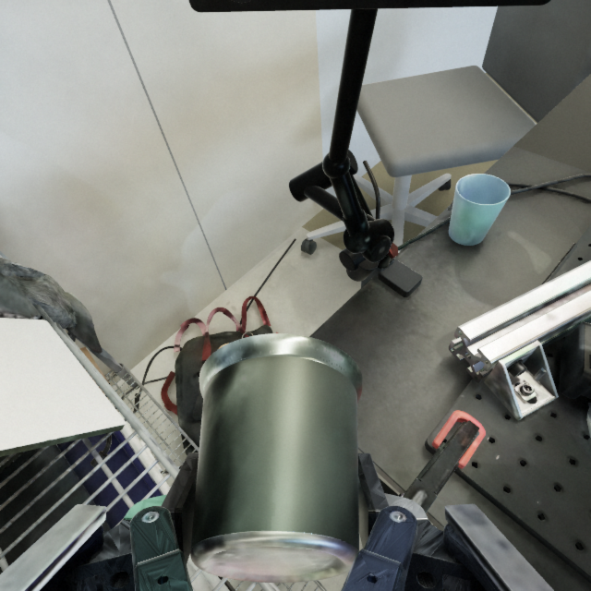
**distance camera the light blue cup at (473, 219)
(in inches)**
Depth: 16.1 inches.

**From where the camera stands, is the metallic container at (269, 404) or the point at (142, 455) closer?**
That would be the metallic container at (269, 404).

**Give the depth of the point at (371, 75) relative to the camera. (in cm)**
Somewhere near 140.3 centimetres.

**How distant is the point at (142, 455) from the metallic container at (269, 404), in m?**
It comes to 0.780 metres.

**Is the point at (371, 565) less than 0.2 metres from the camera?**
yes

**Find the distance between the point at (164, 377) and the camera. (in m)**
Looks like 1.218 metres.

